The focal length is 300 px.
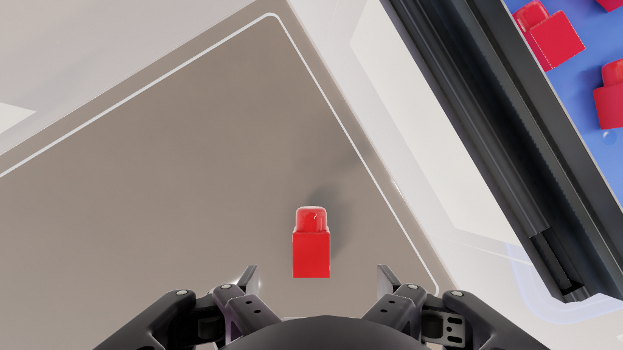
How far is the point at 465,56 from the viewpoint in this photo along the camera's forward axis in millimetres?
115

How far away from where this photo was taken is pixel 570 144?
0.350 feet

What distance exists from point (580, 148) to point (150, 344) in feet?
0.518

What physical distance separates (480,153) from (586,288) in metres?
0.067

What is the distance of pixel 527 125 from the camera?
0.107 metres

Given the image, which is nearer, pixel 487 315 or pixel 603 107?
pixel 487 315

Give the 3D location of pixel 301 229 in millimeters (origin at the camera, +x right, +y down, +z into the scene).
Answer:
(-8, 46, 256)

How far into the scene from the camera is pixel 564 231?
4.61 inches

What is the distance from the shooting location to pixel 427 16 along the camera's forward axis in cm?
11.6

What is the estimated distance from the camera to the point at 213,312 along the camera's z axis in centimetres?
13.3

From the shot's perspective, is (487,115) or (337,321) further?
(487,115)

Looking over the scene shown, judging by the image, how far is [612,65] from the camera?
0.844 feet

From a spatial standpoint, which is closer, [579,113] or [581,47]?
[581,47]

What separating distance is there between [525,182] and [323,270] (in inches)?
6.70

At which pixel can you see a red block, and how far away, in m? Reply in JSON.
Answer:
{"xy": [314, 229], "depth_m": 0.253}

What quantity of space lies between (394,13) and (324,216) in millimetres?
173

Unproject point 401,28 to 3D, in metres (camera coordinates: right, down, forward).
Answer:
(0.036, -0.058, 0.120)

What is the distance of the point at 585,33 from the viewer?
27.8 centimetres
